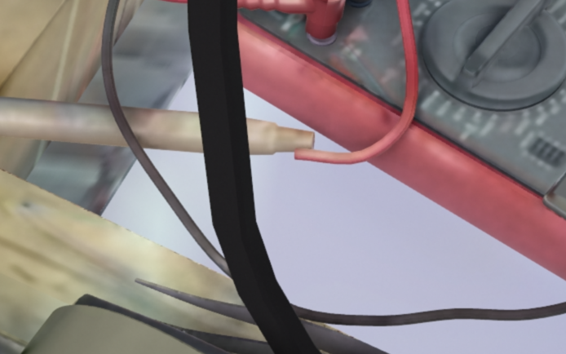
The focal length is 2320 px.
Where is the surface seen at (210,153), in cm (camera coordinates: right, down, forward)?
(-1.4, -0.5, 45.4)

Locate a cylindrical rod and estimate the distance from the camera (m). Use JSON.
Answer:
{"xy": [94, 117], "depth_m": 0.702}

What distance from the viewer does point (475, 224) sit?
0.695m

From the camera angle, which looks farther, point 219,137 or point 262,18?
point 262,18

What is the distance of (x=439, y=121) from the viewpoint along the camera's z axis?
0.692m

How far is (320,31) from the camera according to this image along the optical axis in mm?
703

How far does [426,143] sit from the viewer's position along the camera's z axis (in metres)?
0.688

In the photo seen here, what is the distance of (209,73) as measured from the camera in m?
0.432

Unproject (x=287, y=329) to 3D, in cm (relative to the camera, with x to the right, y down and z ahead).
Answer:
(0.1, 3.3, 49.7)

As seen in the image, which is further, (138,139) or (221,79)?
(138,139)

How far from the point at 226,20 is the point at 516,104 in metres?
0.289

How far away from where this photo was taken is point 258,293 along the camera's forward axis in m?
0.489

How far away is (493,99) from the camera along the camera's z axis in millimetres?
695

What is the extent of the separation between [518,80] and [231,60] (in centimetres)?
28.3

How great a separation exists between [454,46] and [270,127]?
0.062 metres

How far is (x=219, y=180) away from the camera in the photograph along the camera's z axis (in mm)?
460

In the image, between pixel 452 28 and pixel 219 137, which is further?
pixel 452 28

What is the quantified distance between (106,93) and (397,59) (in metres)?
0.089
